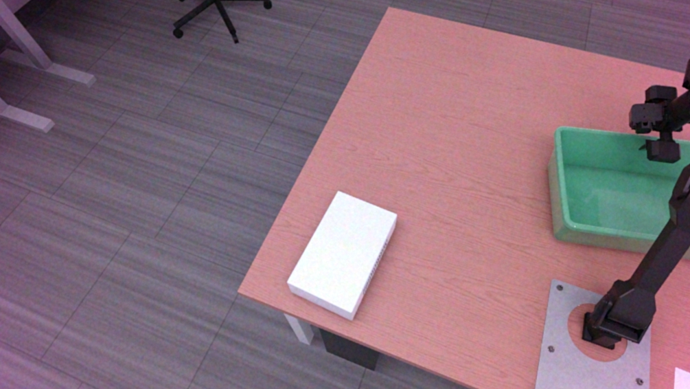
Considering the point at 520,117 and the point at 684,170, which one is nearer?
the point at 684,170

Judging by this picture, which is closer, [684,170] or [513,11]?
[684,170]

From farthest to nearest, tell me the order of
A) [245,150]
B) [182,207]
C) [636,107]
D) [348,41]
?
[348,41]
[245,150]
[182,207]
[636,107]

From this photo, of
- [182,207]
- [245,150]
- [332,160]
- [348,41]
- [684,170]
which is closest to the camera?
[684,170]

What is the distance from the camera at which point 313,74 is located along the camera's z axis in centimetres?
239.2

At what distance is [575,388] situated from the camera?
870mm

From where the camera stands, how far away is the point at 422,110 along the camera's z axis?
1.268 metres

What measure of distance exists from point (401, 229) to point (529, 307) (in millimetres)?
347

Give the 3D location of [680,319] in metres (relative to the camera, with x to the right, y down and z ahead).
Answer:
(0.758, 0.283, 0.939)

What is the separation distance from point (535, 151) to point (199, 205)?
1474 millimetres

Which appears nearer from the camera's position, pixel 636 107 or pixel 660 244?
pixel 660 244

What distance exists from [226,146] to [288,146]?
32.0cm

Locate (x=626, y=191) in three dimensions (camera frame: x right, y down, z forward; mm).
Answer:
(749, -8, 1106)

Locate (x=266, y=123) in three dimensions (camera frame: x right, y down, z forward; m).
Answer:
(-0.417, -0.378, 2.216)

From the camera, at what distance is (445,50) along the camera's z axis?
1.400 metres

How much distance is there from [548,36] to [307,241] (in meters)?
2.240

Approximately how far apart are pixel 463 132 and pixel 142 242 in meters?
1.478

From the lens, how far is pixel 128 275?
1.803 metres

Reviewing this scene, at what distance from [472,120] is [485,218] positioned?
328mm

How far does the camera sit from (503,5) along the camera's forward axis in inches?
104.86

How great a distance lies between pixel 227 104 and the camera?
2290mm

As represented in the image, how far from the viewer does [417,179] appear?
1.145 metres

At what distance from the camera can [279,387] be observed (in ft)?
5.133
